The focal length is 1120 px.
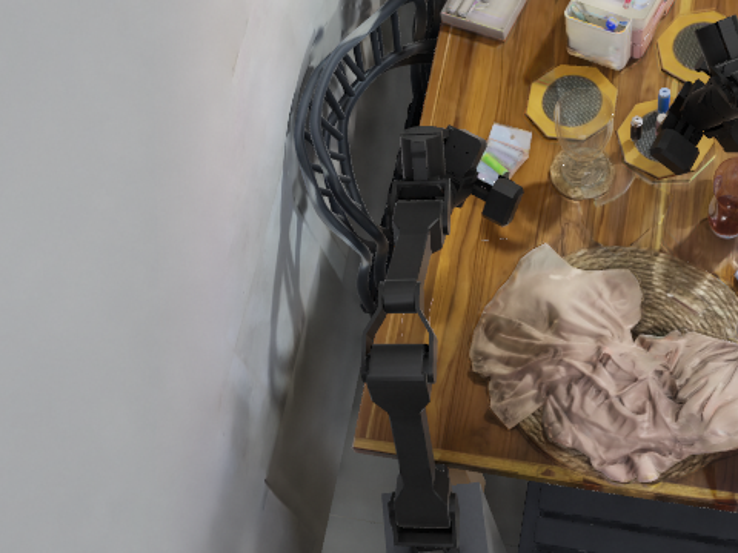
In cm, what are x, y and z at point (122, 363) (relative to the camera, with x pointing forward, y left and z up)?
(135.5, 29.9, -10.5)

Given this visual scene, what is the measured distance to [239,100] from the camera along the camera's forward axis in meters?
1.63

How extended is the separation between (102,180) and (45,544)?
0.41m

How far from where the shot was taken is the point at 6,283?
109.4 cm

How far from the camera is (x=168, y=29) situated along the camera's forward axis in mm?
1383

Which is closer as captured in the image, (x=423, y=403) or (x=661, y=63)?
(x=423, y=403)

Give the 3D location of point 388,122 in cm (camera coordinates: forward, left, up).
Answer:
(250.8, -4.3, 34.4)

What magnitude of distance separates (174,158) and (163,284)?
0.535ft

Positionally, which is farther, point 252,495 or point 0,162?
point 252,495

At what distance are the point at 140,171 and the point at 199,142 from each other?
0.17 metres

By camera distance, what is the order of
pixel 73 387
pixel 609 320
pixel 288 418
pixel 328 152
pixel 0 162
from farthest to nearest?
pixel 288 418 > pixel 328 152 > pixel 609 320 > pixel 73 387 > pixel 0 162

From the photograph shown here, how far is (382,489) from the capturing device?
237.2cm

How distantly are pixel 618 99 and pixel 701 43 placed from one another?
0.28 metres

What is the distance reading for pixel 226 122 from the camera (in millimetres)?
1597

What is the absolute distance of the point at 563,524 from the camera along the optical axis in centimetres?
182.7

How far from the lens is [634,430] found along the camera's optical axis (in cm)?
151.4

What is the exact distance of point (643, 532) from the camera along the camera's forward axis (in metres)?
1.81

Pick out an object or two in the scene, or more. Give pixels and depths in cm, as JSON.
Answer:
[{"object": "crumpled beige cloth", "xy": [641, 427], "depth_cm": 150.9}, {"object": "wine glass", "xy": [581, 108], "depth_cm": 166.2}]
